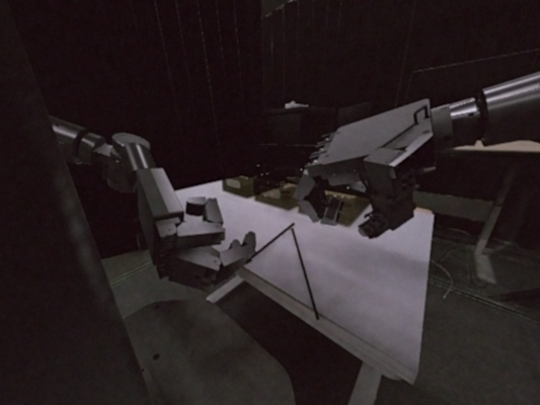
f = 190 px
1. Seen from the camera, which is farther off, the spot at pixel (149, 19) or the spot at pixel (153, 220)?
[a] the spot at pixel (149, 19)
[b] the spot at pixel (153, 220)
a
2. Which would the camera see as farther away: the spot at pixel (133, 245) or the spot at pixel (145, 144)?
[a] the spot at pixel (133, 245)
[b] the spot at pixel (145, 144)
a
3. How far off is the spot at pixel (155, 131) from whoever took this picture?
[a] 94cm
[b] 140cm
b
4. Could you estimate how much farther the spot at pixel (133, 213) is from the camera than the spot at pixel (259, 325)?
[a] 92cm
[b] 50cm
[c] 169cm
b
